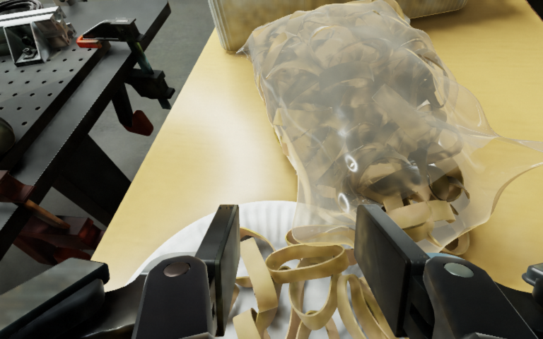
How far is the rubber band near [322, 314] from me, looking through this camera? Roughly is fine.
About 16 centimetres.
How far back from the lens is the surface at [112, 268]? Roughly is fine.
About 22 centimetres.
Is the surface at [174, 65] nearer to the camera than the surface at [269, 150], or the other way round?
The surface at [269, 150].
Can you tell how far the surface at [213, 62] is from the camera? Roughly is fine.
About 38 centimetres.
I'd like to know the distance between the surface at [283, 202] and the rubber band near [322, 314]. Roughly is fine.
About 9 centimetres.
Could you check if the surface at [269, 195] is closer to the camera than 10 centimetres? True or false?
False.
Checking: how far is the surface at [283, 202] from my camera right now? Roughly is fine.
About 22 centimetres.
